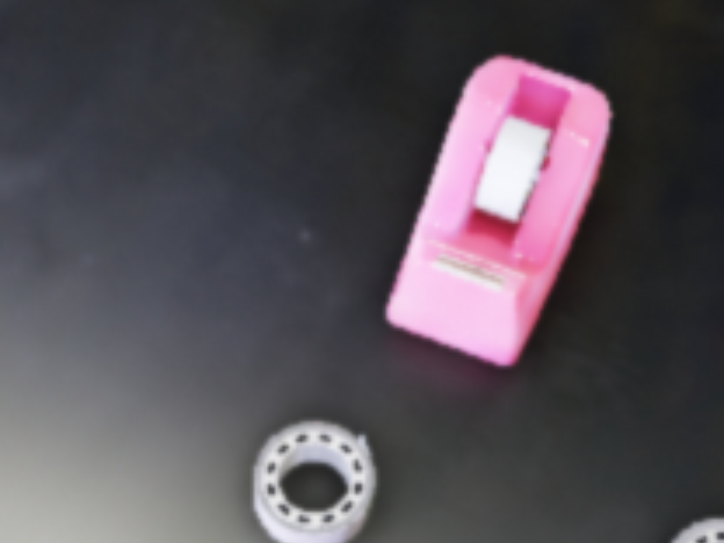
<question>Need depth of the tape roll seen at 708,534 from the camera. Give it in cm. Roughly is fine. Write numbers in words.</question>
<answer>sixty-six centimetres</answer>
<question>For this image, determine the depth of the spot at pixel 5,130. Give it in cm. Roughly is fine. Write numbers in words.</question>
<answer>seventy-four centimetres</answer>
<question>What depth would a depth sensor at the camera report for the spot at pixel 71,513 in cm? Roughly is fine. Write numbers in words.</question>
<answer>sixty-seven centimetres</answer>
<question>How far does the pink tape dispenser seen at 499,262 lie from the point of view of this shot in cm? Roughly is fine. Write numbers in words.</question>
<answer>sixty-nine centimetres</answer>
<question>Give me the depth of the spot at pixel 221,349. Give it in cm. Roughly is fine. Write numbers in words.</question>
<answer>seventy centimetres</answer>
